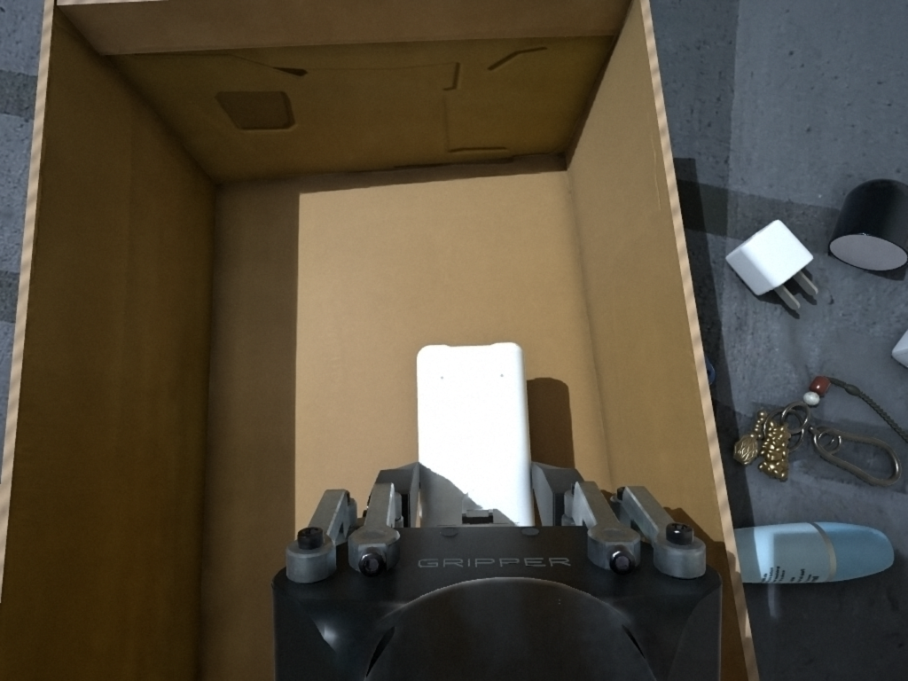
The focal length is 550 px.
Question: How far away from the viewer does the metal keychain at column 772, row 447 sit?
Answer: 276mm

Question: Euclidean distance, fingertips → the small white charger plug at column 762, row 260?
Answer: 182mm

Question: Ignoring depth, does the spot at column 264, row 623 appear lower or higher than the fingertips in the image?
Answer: lower

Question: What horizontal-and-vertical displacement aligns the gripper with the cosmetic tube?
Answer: right 143mm and down 47mm

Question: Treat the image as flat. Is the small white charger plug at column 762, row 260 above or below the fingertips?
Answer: above

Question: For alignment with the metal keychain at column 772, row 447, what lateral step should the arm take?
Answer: right 152mm

